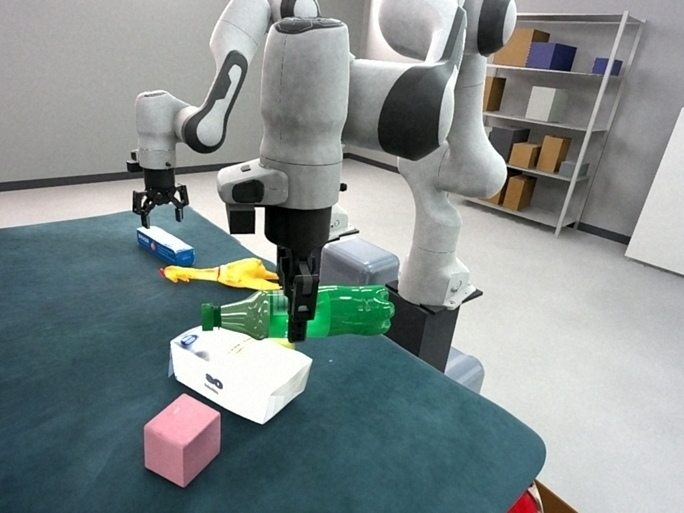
The camera sees the pink cube at pixel 194,441 at a depth of 0.576 metres.
The distance from the camera to the blue box at pixel 159,247 is 1.189 metres.
Of the yellow rubber chicken at pixel 229,276 and the white package at pixel 246,391, the shallower in depth is the white package.
